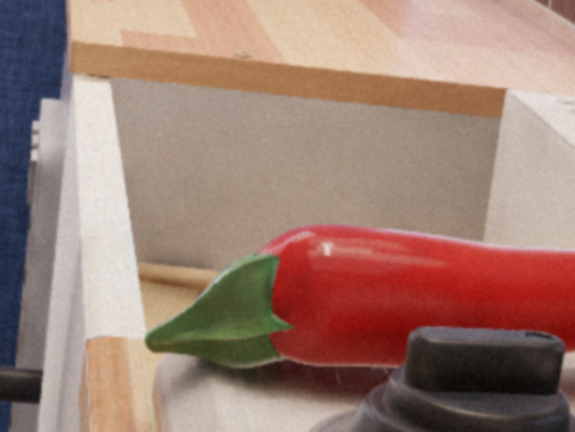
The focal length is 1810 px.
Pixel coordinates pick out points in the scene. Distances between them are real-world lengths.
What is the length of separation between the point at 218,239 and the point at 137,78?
68mm

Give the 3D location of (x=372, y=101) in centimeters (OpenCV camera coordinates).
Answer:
(3.1, -4.3, 67.0)

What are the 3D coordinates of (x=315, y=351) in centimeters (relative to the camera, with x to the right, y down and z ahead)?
(0.4, 2.2, 28.8)

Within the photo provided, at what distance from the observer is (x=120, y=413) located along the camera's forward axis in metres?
0.305

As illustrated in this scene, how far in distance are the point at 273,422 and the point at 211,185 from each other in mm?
397

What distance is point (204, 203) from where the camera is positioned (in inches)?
26.46

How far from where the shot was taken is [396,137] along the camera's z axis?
0.675m

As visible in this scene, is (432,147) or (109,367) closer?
(109,367)

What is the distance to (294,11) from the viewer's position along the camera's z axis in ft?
2.615

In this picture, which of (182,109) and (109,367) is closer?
(109,367)

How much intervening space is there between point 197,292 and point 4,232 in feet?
1.476

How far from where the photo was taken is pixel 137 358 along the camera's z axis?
1.091 ft

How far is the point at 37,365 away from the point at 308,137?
200mm

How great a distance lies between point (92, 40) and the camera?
655mm

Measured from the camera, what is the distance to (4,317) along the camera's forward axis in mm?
1117

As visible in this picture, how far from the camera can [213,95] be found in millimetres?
662

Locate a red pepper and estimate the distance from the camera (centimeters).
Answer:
(330, 310), 28.6 centimeters
